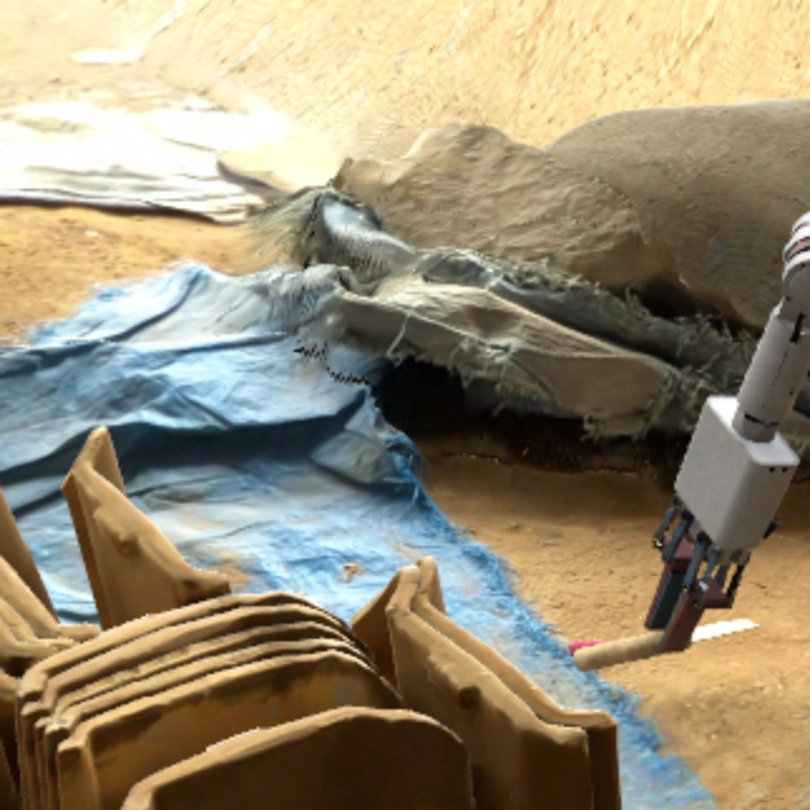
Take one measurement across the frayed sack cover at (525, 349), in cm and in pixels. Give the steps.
Real size ≈ 23.1 cm
Edge pixels: (510, 459), (545, 212)
Size in pixels = √((545 - 510)² + (459 - 212)²) = 249 px
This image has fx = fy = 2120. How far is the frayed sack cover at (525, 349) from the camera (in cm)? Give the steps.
Distance from the camera = focal length · real size / size in pixels = 2120 · 23.1 / 249 = 196.7 cm
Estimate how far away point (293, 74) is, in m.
2.68
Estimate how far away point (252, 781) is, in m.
1.15
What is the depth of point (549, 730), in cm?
116.1
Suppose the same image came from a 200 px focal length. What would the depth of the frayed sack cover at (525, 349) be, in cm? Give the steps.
Distance from the camera = focal length · real size / size in pixels = 200 · 23.1 / 249 = 18.6 cm
